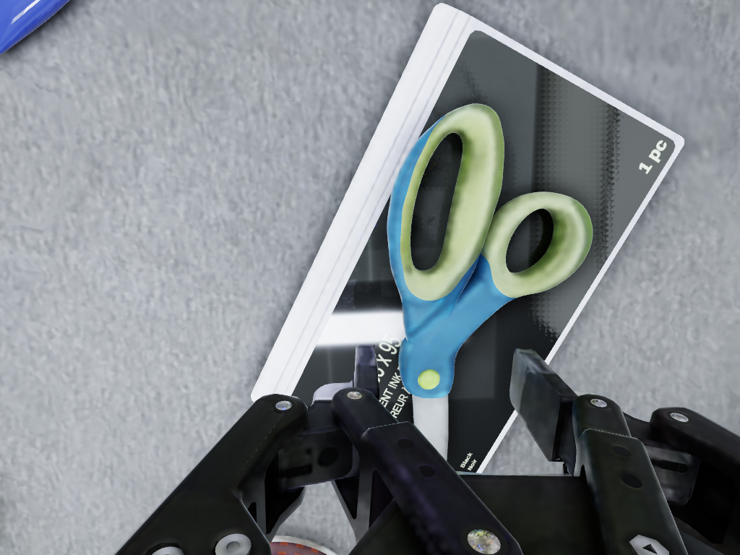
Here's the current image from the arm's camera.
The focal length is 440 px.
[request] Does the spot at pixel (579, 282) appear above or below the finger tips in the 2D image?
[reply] above
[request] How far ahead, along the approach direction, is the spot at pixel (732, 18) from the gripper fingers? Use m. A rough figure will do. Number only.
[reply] 0.05
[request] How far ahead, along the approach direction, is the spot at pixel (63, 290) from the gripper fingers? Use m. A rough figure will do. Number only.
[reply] 0.05
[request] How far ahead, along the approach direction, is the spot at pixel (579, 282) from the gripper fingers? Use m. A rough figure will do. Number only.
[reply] 0.04
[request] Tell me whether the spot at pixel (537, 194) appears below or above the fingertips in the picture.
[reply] above
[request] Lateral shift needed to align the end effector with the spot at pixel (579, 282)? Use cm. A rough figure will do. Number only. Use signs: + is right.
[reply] 7
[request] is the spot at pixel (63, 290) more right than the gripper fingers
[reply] no
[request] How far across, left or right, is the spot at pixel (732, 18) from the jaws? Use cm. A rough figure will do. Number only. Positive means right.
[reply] 13
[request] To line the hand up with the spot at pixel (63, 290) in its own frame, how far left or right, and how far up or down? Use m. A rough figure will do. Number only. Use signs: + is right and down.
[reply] [-0.17, -0.02]
